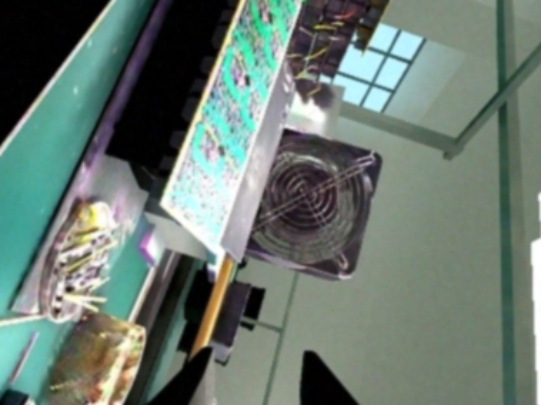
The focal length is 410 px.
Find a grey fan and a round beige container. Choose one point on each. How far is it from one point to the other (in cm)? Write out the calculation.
Grey fan: pixel (317, 210), depth ≈ 53.3 cm
Round beige container: pixel (84, 368), depth ≈ 34.9 cm
Gap across the image ≈ 26.6 cm
Depth gap = 53.3 - 34.9 = 18.4 cm
Total distance = sqrt(gap across the image^2 + depth gap^2) = sqrt(26.6^2 + 18.4^2) = 32.3 cm
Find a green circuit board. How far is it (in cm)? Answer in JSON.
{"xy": [244, 96], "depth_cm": 36.2}
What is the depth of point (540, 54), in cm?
113.6
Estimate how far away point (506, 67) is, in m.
1.35
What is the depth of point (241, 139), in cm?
37.3
